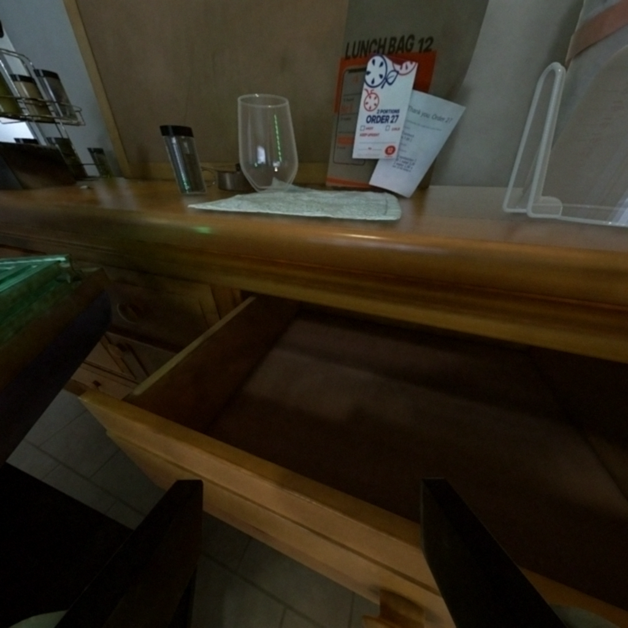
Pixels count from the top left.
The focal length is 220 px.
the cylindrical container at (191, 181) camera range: 35cm
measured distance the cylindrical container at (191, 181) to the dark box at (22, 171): 40cm
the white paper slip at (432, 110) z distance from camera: 31cm
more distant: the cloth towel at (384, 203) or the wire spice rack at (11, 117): the wire spice rack
